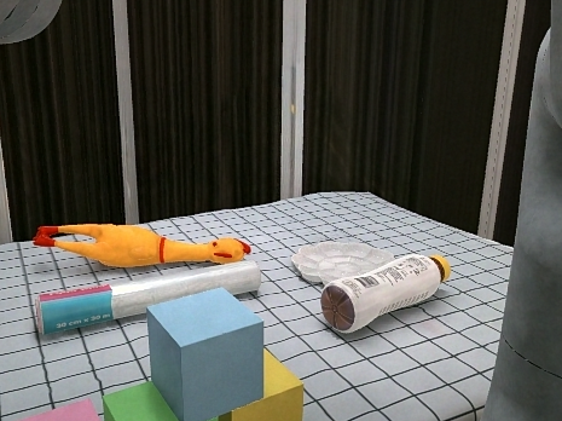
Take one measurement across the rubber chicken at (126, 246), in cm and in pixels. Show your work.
Physical span ~ 32.9 cm
Edge pixels: (34, 240), (245, 254)
Apparent span = sqrt((245 - 34)**2 + (254 - 240)**2) = 211 px
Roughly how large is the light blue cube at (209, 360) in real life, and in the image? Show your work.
Physical span ~ 9.6 cm
Edge pixels: (192, 295), (223, 413)
Apparent span = sqrt((223 - 192)**2 + (413 - 295)**2) = 122 px
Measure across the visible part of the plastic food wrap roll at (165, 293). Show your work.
Physical span ~ 29.6 cm
Edge pixels: (36, 315), (261, 278)
Apparent span = sqrt((261 - 36)**2 + (315 - 278)**2) = 228 px
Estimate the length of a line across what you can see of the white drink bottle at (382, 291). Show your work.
Physical span ~ 5.6 cm
Edge pixels: (375, 269), (389, 311)
Apparent span = sqrt((389 - 375)**2 + (311 - 269)**2) = 44 px
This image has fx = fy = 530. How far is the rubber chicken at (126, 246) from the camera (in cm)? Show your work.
Distance from the camera = focal length * physical span / apparent span = 530 * 32.9 / 211 = 82.6 cm
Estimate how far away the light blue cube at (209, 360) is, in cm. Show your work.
Distance from the camera = focal length * physical span / apparent span = 530 * 9.6 / 122 = 41.7 cm
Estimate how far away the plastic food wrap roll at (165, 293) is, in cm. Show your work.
Distance from the camera = focal length * physical span / apparent span = 530 * 29.6 / 228 = 68.8 cm
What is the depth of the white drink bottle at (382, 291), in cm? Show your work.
Distance from the camera = focal length * physical span / apparent span = 530 * 5.6 / 44 = 67.5 cm
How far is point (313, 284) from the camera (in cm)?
80.2
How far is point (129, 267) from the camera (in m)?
0.855
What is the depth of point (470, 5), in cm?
126.8
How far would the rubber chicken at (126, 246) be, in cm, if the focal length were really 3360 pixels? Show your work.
Distance from the camera = focal length * physical span / apparent span = 3360 * 32.9 / 211 = 523.9 cm
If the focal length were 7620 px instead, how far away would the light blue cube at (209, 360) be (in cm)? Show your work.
Distance from the camera = focal length * physical span / apparent span = 7620 * 9.6 / 122 = 599.6 cm
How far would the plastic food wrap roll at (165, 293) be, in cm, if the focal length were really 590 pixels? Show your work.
Distance from the camera = focal length * physical span / apparent span = 590 * 29.6 / 228 = 76.6 cm
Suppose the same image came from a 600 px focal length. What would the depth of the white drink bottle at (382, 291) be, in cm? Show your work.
Distance from the camera = focal length * physical span / apparent span = 600 * 5.6 / 44 = 76.4 cm
